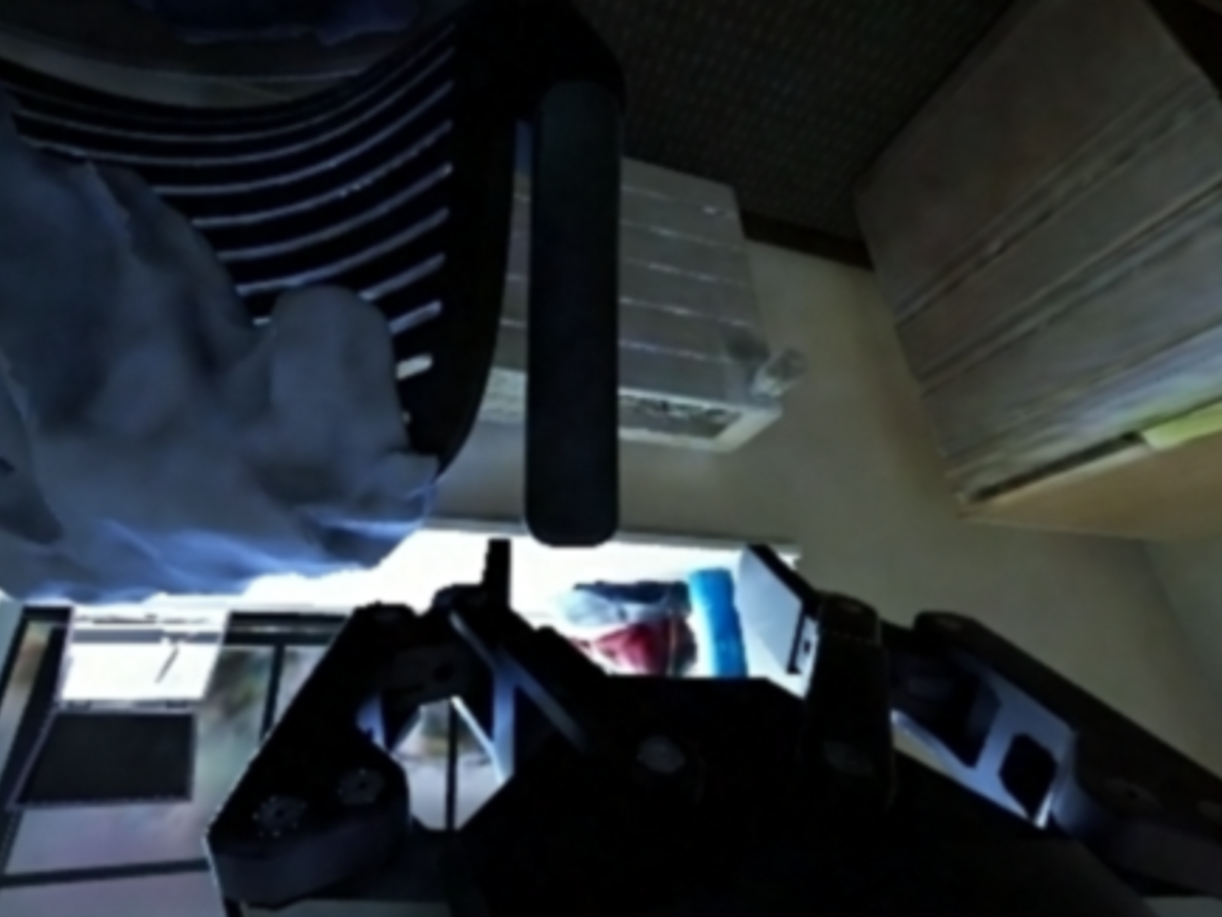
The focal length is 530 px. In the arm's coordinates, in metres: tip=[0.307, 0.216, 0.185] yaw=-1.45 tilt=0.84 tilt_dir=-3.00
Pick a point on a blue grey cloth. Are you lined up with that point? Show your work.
Blue grey cloth: at (21, 444)
Going straight down, the gripper lands at: (580, 86)
Error right in the image ≈ -0.301 m
Error up in the image ≈ -0.095 m
Image right, in the arm's axes = (cos(yaw), sin(yaw)) = (cos(-1.45), sin(-1.45)) = (0.121, -0.993)
Image up, in the arm's axes = (-sin(yaw), cos(yaw)) = (0.993, 0.121)
Move = error right × image right + error up × image up = -0.301 × (0.121, -0.993) + (-0.095) × (0.993, 0.121) = (-0.131, 0.287) m
Target = tip + move = (0.307, 0.216) + (-0.131, 0.287) = (0.176, 0.503) m
Distance to move = √((-0.131)² + 0.287²) = 0.315 m
Lined up (within 0.02 m)? 0.315 ≥ 0.02, so no
